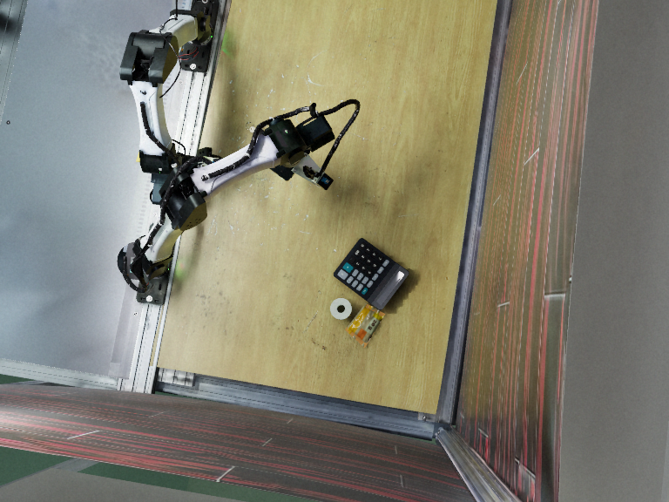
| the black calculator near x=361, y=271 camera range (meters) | 1.76 |
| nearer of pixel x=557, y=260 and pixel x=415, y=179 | pixel x=557, y=260 |
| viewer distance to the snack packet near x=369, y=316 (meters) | 1.74 |
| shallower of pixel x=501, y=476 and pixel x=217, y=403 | pixel x=501, y=476 |
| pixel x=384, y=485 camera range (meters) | 1.00 |
